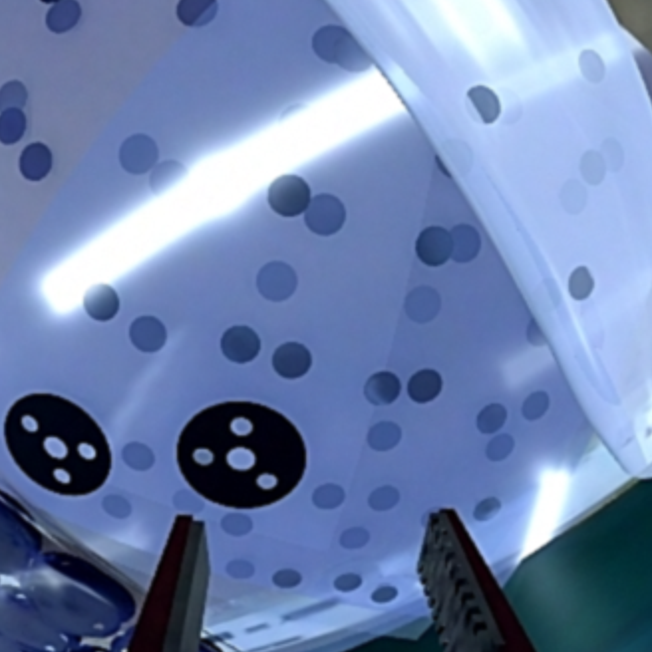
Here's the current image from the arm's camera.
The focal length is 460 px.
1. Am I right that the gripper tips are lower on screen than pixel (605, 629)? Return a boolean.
false
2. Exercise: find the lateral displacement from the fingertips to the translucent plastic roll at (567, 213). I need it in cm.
6.4 centimeters to the right
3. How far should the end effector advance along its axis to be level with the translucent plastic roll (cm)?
2.0 centimeters
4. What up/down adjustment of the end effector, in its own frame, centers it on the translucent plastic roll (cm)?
8.0 centimeters up
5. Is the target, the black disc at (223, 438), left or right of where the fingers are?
left
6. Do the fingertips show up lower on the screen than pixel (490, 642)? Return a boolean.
false
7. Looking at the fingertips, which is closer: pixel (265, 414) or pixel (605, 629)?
pixel (265, 414)
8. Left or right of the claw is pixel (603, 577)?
right
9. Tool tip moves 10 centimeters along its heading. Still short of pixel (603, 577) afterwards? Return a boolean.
false
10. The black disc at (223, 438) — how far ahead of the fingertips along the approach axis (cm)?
5.5 centimeters
